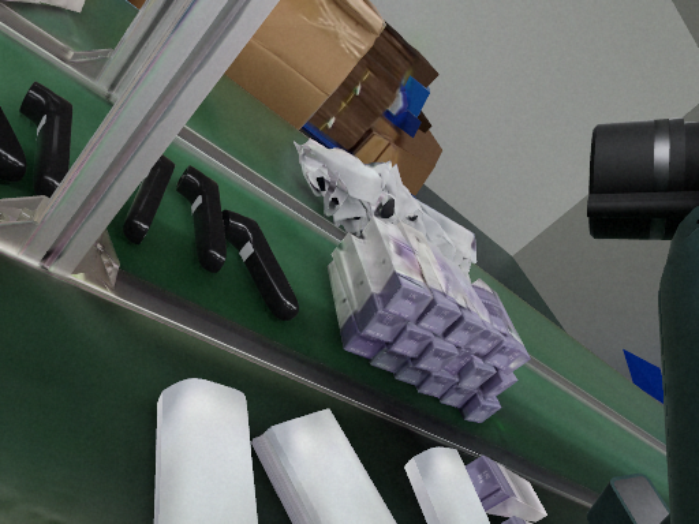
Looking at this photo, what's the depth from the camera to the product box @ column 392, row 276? 65.6cm.
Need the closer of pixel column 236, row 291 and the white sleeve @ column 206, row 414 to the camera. The white sleeve @ column 206, row 414.
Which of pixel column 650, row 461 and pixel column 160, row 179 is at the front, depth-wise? Pixel column 160, row 179.
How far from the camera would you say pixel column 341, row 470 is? 48.1cm.
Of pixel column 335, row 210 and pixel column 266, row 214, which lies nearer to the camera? Pixel column 266, row 214.
